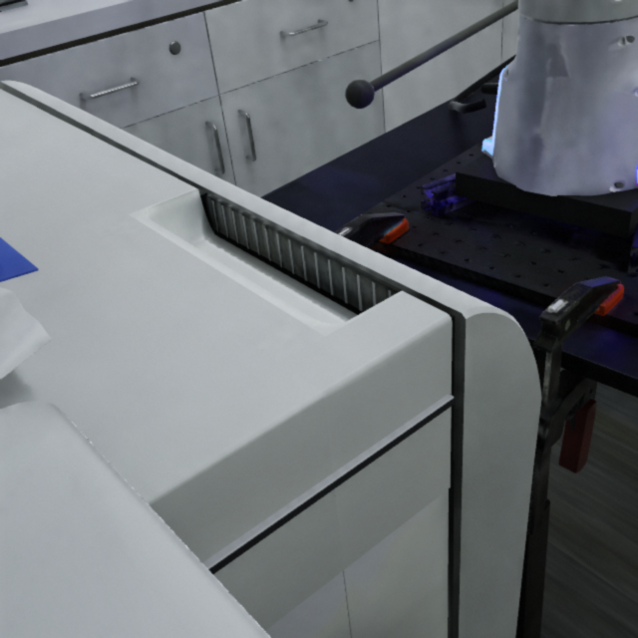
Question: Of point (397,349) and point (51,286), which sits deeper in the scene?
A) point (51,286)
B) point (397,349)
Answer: A) point (51,286)

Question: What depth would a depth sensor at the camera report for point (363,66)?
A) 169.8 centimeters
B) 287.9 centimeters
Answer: A) 169.8 centimeters

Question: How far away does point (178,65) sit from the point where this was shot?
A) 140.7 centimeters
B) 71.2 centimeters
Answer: A) 140.7 centimeters

